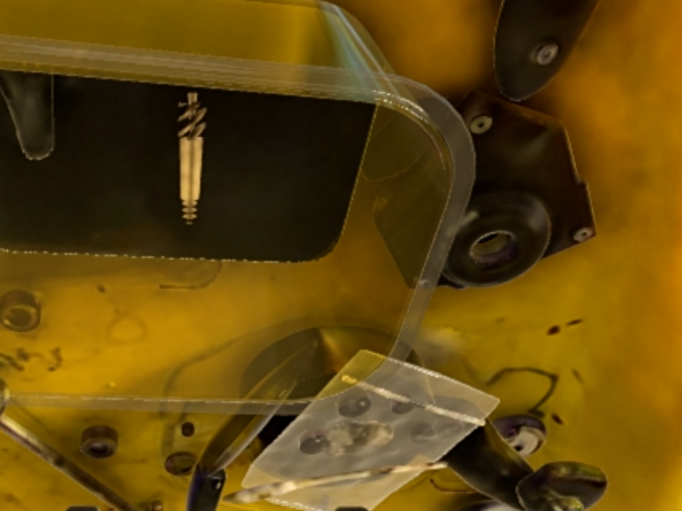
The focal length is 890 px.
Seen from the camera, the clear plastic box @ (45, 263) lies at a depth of 198 millimeters.
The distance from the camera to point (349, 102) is 185 millimeters.
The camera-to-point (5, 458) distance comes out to 258 millimeters.
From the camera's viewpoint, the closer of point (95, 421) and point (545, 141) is point (545, 141).
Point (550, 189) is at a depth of 213 millimeters.
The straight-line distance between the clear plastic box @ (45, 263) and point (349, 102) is 77 millimeters.
